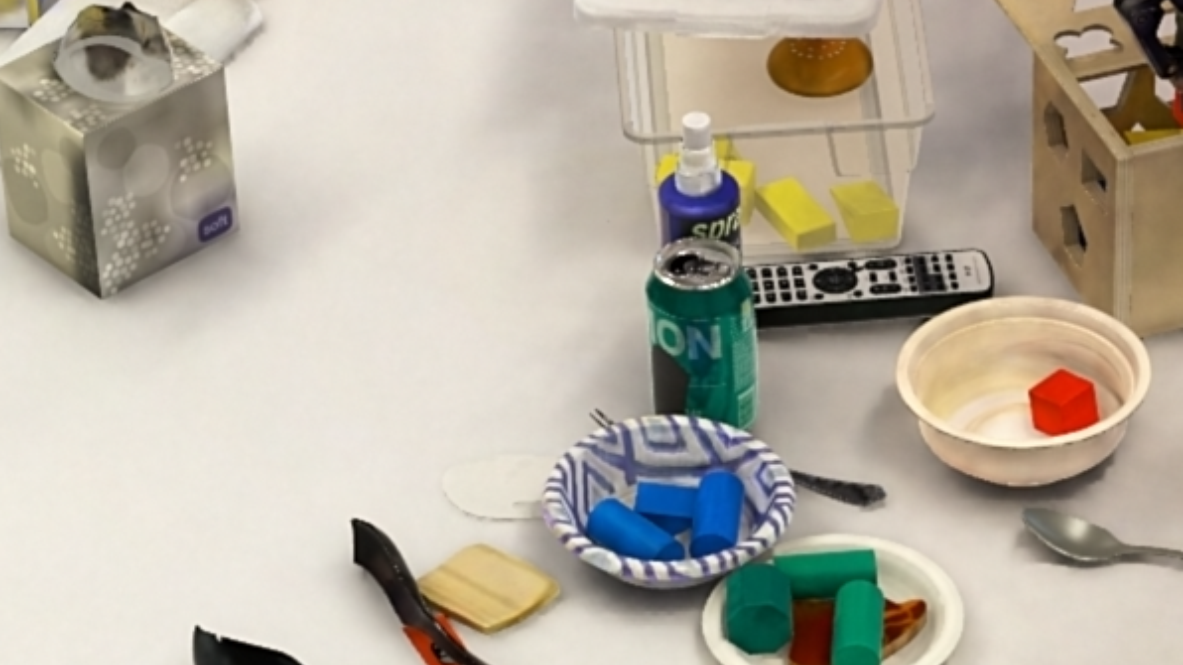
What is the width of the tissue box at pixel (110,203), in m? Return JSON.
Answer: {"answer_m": 0.16}
